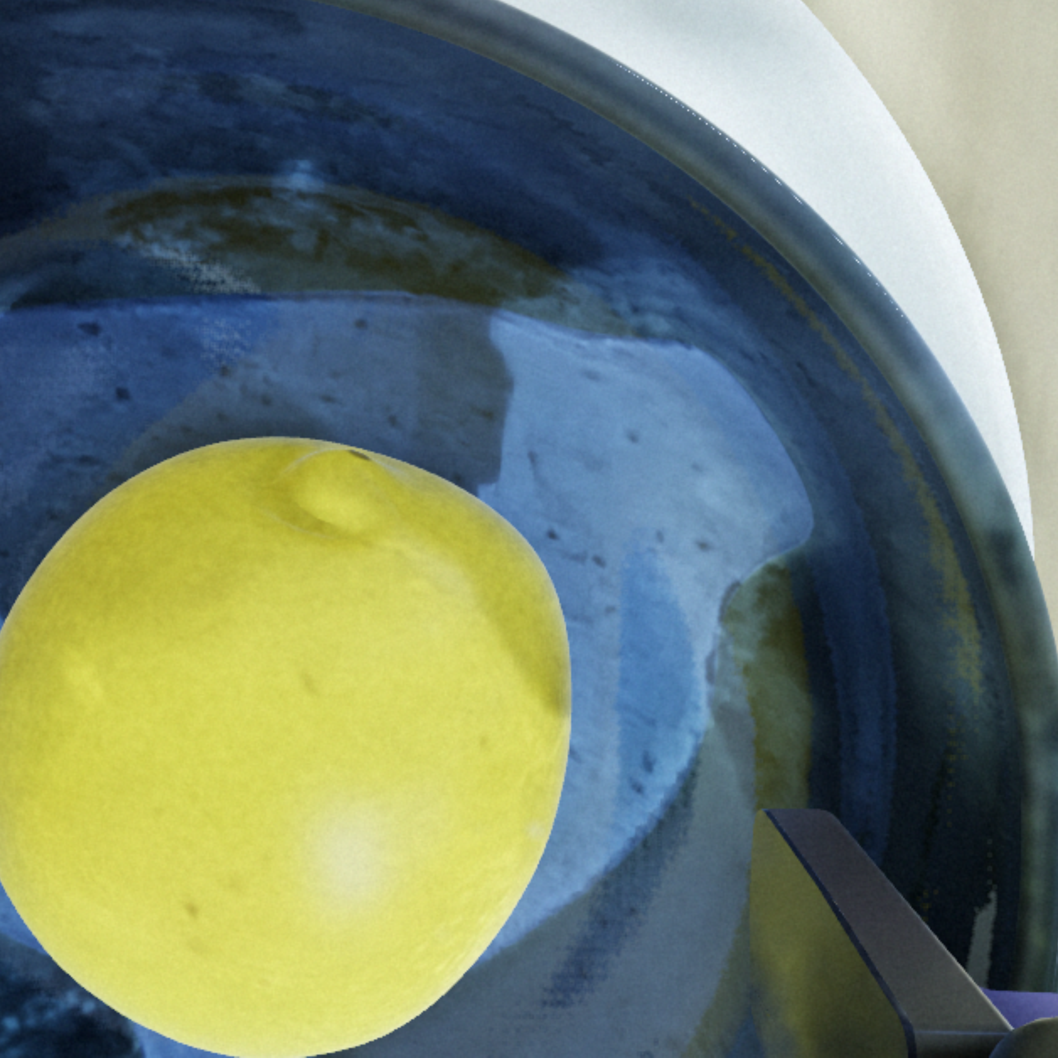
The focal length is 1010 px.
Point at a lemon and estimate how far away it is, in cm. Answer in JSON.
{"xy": [184, 699], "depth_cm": 9.1}
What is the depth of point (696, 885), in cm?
14.9
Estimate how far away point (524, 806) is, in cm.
10.6
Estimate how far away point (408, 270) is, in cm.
13.7
